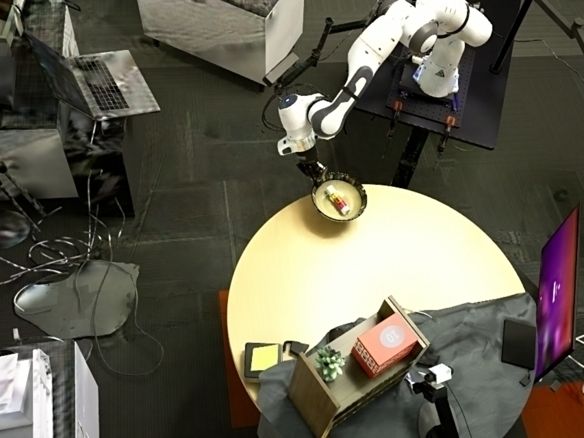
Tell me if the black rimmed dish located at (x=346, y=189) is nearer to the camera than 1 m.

No

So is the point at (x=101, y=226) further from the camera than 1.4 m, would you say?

Yes

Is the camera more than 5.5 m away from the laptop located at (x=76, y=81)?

No

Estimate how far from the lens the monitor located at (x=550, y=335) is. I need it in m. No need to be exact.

2.2 m

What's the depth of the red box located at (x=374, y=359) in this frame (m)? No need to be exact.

1.7 m

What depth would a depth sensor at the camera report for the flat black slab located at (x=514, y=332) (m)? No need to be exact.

2.2 m

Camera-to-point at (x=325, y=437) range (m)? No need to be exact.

1.9 m

